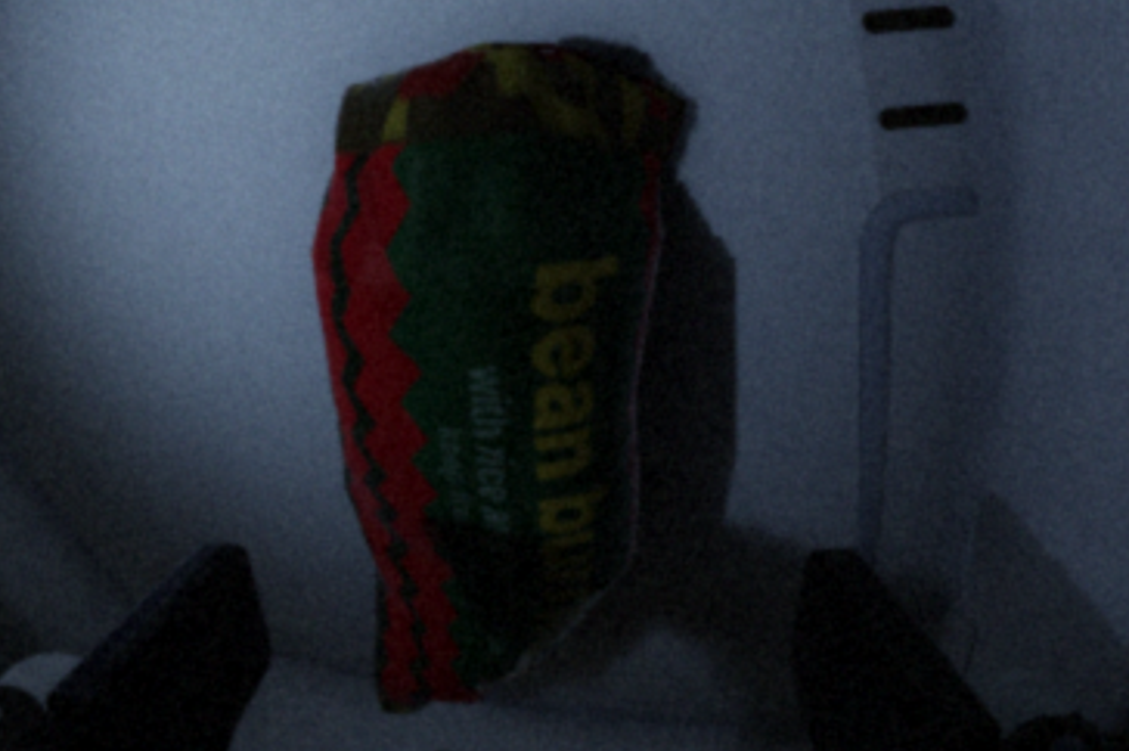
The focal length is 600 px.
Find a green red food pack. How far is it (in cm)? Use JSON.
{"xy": [550, 184], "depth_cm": 8.2}
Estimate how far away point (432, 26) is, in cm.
9.3
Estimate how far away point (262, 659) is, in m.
0.074
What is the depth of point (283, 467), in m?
0.181
